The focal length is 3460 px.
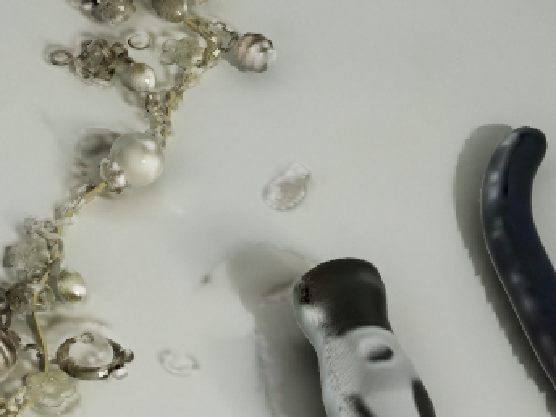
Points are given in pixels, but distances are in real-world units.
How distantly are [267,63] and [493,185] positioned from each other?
2.36 inches

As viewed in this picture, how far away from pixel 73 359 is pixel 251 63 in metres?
0.089

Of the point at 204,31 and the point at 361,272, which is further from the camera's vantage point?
the point at 204,31

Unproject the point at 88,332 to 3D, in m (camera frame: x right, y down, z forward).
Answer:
(-0.036, 0.024, 0.663)

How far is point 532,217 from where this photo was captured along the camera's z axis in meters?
0.681

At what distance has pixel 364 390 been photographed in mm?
630

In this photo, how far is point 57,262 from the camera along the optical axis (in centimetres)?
67.3

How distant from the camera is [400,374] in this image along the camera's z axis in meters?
0.633

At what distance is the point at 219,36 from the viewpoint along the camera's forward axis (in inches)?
28.52

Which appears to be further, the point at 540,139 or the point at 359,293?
the point at 540,139

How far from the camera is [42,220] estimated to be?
0.682 metres

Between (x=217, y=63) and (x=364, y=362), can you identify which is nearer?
(x=364, y=362)

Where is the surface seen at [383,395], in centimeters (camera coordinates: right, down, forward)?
(1.9, 3.4, 62.8)

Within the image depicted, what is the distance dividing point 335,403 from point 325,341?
0.016 m

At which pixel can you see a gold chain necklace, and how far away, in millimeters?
(138, 155), 686 millimeters

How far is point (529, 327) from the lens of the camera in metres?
0.660

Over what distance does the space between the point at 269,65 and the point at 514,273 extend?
0.263ft

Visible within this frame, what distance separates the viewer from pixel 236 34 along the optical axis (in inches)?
28.62
